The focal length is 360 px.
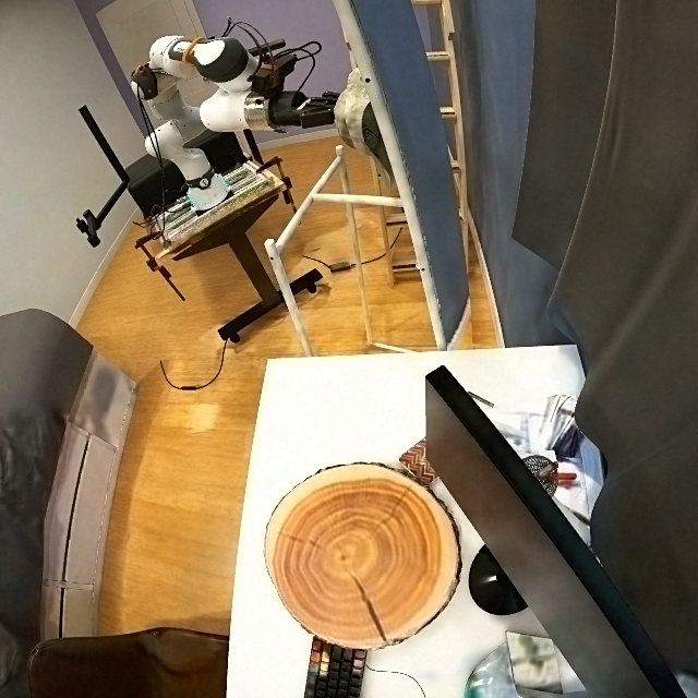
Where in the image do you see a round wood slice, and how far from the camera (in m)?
(385, 565), 0.531 m

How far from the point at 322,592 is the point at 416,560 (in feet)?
0.56

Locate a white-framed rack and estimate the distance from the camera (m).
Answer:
(438,217), 0.670 m

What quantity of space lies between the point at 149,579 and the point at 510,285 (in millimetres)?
2056

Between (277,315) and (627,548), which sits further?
(277,315)

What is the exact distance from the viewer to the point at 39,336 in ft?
3.95

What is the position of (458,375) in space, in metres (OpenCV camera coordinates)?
(0.239, 0.058, 0.761)

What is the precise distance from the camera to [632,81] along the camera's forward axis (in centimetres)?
23.0

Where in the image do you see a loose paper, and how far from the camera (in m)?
[568,490], 0.577 m

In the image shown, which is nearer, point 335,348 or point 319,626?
point 319,626

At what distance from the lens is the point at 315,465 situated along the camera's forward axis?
716mm

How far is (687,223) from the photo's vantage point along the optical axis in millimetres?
236

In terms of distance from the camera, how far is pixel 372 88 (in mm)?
359

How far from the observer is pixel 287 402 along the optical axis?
80.6cm

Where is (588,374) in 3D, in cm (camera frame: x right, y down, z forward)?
(42.5, 4.6, 54.4)

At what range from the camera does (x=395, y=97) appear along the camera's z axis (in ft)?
1.33

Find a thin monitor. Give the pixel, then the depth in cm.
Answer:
(498,497), 28.6 cm

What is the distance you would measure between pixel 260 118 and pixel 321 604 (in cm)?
89.6

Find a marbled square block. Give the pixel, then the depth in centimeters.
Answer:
(538,653), 41.7 centimeters

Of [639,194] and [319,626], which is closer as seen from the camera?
[639,194]

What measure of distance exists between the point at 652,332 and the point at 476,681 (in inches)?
24.65

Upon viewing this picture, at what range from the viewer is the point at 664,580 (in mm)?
241
